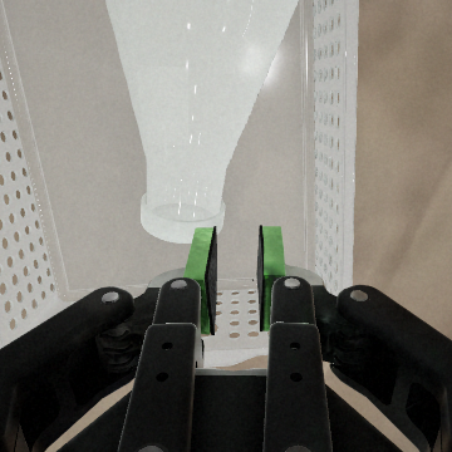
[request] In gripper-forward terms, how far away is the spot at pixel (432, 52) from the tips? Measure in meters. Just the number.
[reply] 0.140
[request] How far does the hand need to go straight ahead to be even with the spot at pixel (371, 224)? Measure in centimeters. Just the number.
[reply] 12.6
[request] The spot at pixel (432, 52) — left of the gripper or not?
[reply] no
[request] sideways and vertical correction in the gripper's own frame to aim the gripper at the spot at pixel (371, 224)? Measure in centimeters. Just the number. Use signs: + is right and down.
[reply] 9.4, 4.8
